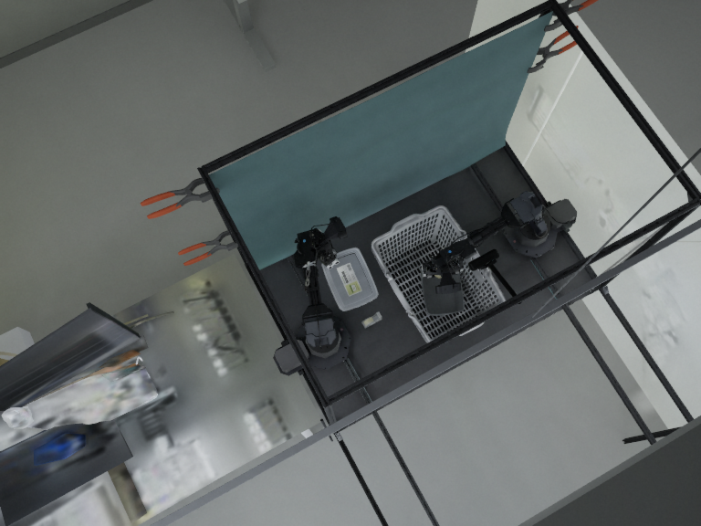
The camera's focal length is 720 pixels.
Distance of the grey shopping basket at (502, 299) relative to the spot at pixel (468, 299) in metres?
0.27 m
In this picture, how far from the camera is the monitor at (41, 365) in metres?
2.47 m
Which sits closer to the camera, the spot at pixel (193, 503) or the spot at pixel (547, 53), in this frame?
the spot at pixel (193, 503)
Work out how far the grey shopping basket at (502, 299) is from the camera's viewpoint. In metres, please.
2.58 m
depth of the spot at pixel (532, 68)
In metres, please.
2.50 m
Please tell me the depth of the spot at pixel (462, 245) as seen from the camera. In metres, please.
2.51 m
